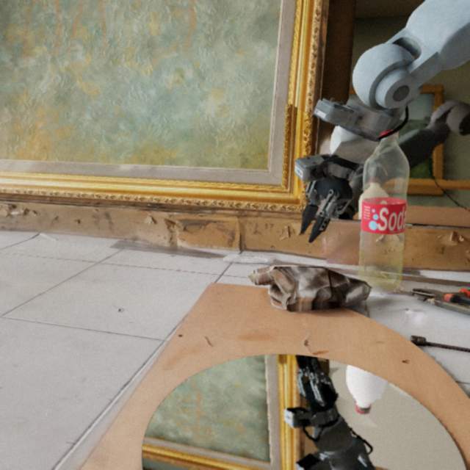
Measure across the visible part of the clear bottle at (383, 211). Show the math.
True size: about 29.6 cm
Endpoints: (380, 292), (387, 139)
Apparent size = sqrt((387 - 380)^2 + (292 - 139)^2) = 153 px
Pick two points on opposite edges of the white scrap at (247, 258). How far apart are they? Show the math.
True size: about 12.7 cm
Endpoints: (224, 258), (275, 258)
Apparent size = 275 - 224 = 51 px
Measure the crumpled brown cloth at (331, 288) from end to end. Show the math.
True size: about 19.8 cm
Endpoints: (268, 288), (372, 288)
Apparent size = 372 - 268 = 104 px
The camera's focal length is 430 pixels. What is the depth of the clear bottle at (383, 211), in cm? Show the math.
Distance from the camera = focal length * true size / apparent size = 430 * 29.6 / 153 = 83.2 cm
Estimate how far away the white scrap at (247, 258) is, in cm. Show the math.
Distance from the camera = focal length * true size / apparent size = 430 * 12.7 / 51 = 107.1 cm
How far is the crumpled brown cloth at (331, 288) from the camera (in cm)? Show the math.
Distance from the camera = focal length * true size / apparent size = 430 * 19.8 / 104 = 81.9 cm
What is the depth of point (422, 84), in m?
0.65
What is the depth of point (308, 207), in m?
0.80
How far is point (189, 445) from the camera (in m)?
0.44
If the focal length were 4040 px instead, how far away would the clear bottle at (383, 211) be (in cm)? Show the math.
Distance from the camera = focal length * true size / apparent size = 4040 * 29.6 / 153 = 781.6 cm
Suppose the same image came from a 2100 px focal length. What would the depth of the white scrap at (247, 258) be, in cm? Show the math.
Distance from the camera = focal length * true size / apparent size = 2100 * 12.7 / 51 = 522.9 cm
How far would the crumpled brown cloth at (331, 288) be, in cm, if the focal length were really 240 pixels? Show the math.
Distance from the camera = focal length * true size / apparent size = 240 * 19.8 / 104 = 45.7 cm
